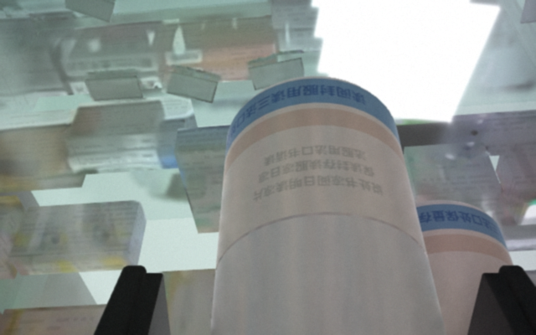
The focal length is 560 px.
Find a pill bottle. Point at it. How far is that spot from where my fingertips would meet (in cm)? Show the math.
Where the fingertips would meet: pixel (319, 316), depth ≈ 10.5 cm
Pill bottle: pixel (352, 147), depth ≈ 10.5 cm
Forward = object depth - fingertip depth = 10.5 - 10.5 = 0.0 cm
Right of the fingertips ≈ 0.6 cm
Down from the fingertips ≈ -3.1 cm
Total distance = sqrt(forward^2 + right^2 + down^2) = sqrt(0.0^2 + 0.6^2 + (-3.1)^2) = 3.2 cm
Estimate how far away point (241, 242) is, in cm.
9.6
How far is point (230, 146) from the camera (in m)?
0.121
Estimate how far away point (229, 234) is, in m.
0.102
